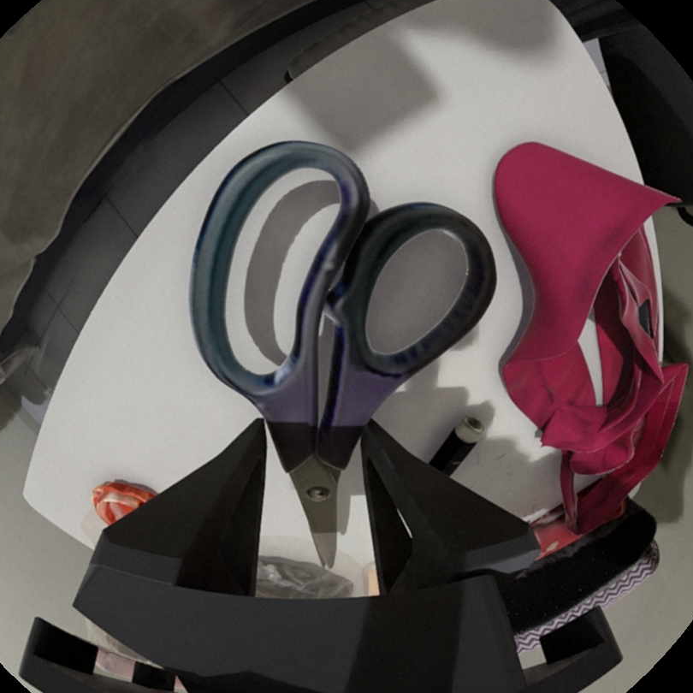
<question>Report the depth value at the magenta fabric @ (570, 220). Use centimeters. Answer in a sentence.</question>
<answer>The magenta fabric @ (570, 220) lies at roughly 8.6 cm from the camera.</answer>
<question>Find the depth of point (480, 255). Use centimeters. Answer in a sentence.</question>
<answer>The camera sees point (480, 255) at a depth of 8.0 cm.</answer>
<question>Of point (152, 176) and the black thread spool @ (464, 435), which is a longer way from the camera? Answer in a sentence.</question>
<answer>Comparing how far point (152, 176) and the black thread spool @ (464, 435) are from the camera, the farther is point (152, 176).</answer>
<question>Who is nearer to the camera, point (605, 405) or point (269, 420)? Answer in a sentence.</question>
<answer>For point (605, 405) versus point (269, 420), closer to the camera is point (269, 420).</answer>
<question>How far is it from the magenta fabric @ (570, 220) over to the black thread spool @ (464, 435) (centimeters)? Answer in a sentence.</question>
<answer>A string stretched from the magenta fabric @ (570, 220) to the black thread spool @ (464, 435) would measure 11.1 cm.</answer>
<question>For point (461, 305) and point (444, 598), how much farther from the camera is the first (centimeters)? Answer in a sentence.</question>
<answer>Depth-wise, point (461, 305) exceeds point (444, 598) by 5.6 cm.</answer>
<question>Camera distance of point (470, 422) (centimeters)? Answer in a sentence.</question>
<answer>The z-distance from the camera to point (470, 422) is 15.5 cm.</answer>
